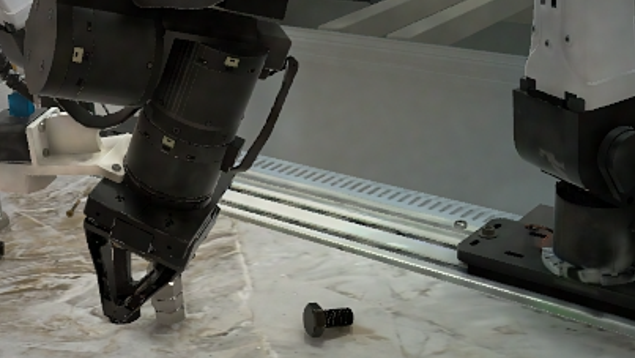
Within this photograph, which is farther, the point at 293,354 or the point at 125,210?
the point at 293,354

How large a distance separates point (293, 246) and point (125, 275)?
0.239 meters

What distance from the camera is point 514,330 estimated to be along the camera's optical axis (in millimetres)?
729

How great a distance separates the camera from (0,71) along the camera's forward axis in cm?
58.1

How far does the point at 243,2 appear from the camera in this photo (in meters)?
0.527

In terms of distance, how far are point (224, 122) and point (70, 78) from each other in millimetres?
94

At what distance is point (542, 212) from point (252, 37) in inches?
16.12

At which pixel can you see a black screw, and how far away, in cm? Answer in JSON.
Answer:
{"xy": [315, 327], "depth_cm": 72.0}

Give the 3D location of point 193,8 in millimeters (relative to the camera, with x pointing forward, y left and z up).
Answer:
(521, 64, 87)

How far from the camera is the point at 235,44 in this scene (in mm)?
549

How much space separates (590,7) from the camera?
0.665 meters

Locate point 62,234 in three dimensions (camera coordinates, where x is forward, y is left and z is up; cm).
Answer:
(91.9, 23.4, -5.0)

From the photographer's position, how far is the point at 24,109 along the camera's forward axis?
1.989ft

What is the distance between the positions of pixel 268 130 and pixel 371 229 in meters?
0.333

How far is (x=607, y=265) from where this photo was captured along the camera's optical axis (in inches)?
29.33

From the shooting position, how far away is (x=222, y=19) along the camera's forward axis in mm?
556
